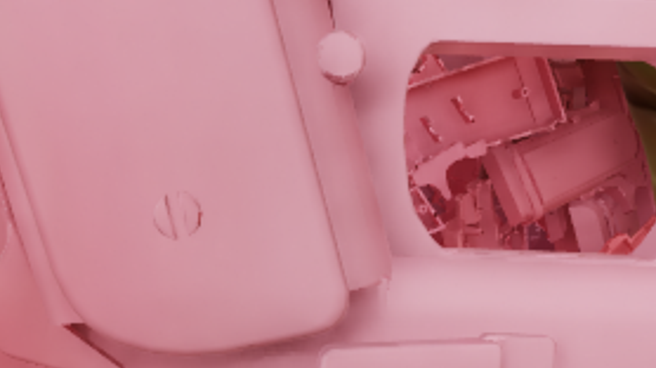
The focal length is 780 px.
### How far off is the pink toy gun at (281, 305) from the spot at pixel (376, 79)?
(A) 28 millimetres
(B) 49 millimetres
A

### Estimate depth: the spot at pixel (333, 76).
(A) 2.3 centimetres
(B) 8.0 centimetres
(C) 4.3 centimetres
B

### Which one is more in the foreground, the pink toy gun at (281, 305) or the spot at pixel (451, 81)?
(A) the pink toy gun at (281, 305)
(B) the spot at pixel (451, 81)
A

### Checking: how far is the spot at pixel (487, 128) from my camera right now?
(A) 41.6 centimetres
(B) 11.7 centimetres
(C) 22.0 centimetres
A

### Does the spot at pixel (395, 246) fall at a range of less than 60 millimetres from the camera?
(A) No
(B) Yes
A

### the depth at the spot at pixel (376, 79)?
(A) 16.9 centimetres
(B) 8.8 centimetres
B

